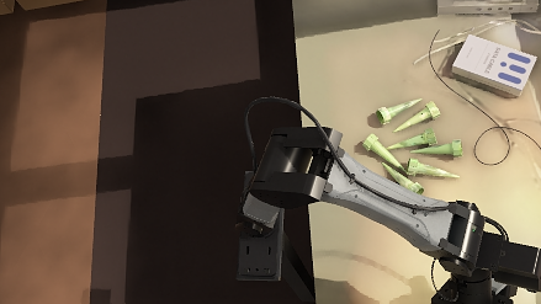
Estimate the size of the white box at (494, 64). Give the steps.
True size ~ 13.9 cm
Endpoints: (459, 52), (528, 77)
Apparent size = sqrt((528 - 459)**2 + (77 - 52)**2) = 73 px
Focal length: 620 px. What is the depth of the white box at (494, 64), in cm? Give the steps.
Distance from the camera = focal length * true size / apparent size = 620 * 13.9 / 73 = 118.1 cm
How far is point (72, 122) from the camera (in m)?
2.253
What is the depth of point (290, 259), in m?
1.370
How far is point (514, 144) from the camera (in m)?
1.182
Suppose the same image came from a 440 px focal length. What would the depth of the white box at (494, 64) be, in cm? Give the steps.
Distance from the camera = focal length * true size / apparent size = 440 * 13.9 / 73 = 83.8 cm
